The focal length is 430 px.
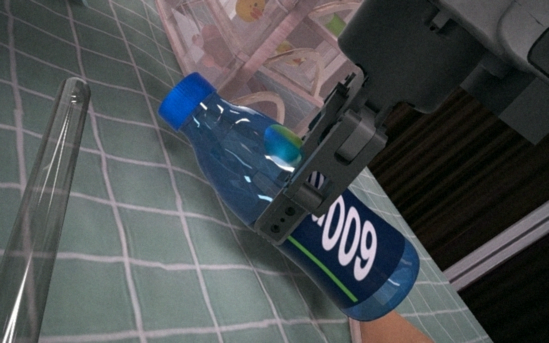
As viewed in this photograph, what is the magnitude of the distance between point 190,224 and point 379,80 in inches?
5.81

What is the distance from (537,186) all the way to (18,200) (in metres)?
0.751

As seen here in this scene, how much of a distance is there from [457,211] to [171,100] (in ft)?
2.127

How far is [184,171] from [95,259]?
4.35 inches

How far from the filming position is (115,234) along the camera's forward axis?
0.227 m

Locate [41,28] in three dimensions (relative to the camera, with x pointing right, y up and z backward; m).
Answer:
(-0.172, 0.106, -0.315)

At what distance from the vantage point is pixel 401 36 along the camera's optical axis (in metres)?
0.221

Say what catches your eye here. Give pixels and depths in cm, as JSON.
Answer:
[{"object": "clear test tube", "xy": [24, 289], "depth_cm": 15.4}]

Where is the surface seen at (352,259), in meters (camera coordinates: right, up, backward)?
(0.051, -0.057, -0.278)

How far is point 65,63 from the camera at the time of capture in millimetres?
306

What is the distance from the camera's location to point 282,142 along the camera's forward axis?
0.275 meters

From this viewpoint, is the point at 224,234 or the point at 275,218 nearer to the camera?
the point at 275,218

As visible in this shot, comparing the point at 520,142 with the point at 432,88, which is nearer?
the point at 432,88

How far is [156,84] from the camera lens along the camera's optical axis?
37.3 centimetres

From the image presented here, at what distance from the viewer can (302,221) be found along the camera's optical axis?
0.274 meters

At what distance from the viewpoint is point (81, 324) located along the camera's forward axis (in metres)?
0.183

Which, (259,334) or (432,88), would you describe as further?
(259,334)

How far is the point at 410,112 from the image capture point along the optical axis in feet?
2.781
